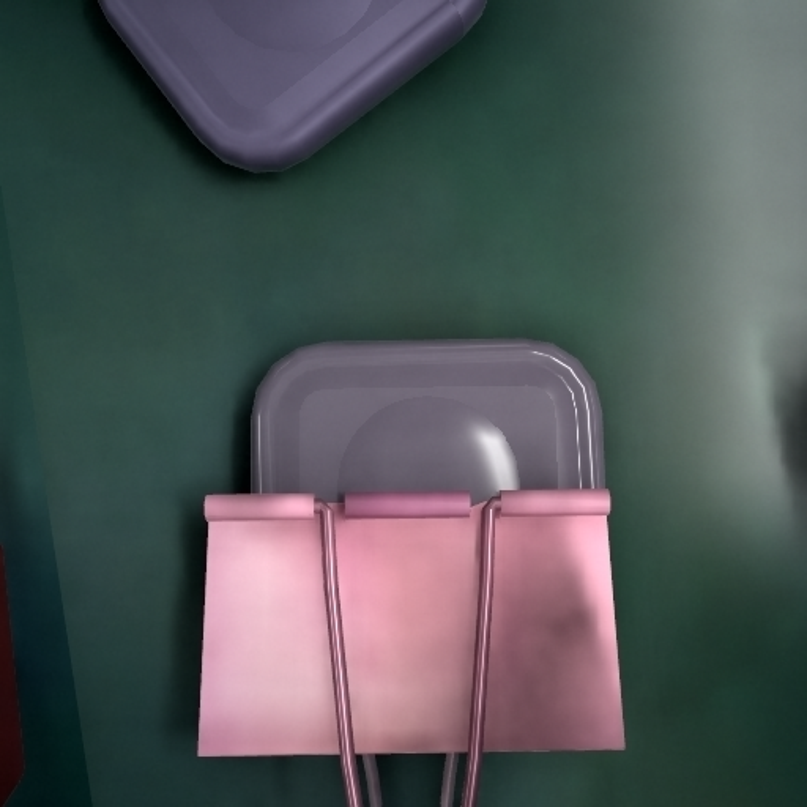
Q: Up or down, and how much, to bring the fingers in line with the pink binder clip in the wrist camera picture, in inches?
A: down: 0.7
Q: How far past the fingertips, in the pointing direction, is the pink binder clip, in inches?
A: 1.4
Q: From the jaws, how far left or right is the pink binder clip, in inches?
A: left: 0.5
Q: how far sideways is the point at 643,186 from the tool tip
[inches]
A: right: 1.3
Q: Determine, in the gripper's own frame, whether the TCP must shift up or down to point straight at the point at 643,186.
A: up
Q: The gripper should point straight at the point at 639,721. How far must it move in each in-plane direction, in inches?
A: right: 1.3, down: 1.5
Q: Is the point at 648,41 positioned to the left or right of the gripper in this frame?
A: right
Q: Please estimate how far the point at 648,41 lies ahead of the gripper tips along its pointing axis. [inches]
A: 2.8
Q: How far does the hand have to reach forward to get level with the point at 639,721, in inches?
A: 2.1
